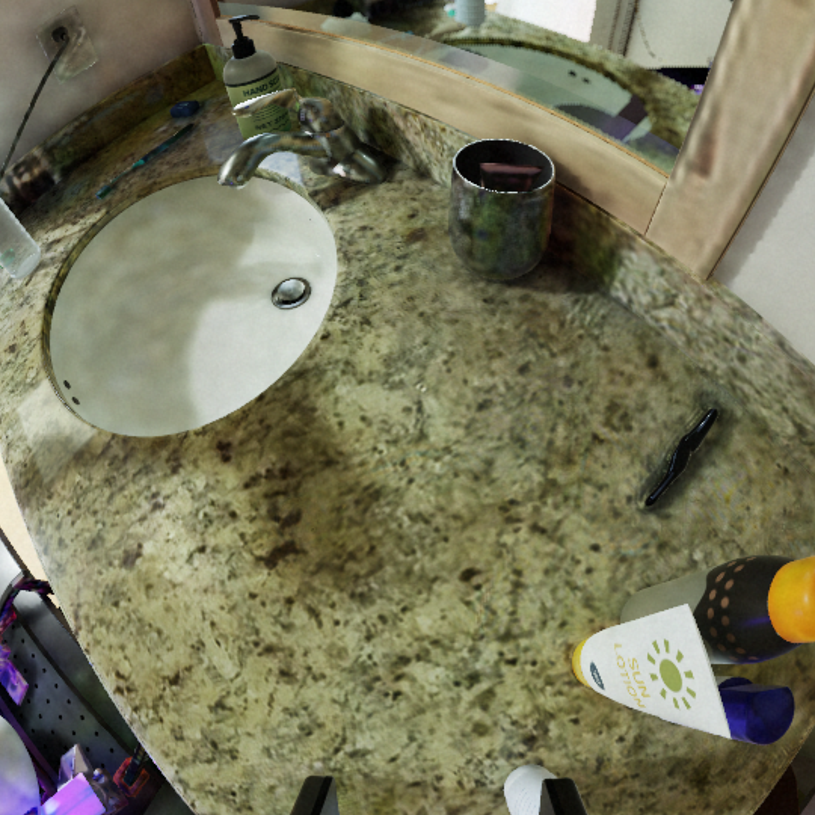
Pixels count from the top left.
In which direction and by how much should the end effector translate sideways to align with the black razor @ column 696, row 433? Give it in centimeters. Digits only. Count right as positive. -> +20.2
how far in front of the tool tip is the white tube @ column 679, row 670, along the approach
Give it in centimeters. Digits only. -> 7.9
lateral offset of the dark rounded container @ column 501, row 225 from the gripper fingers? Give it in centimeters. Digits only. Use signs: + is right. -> +4.6
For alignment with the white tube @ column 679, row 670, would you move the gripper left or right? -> right
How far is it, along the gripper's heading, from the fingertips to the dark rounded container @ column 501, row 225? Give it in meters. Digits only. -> 0.239
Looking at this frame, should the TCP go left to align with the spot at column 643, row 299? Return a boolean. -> false
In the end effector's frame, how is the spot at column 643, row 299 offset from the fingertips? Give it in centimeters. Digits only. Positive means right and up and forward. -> +17.6, +23.1, +28.7
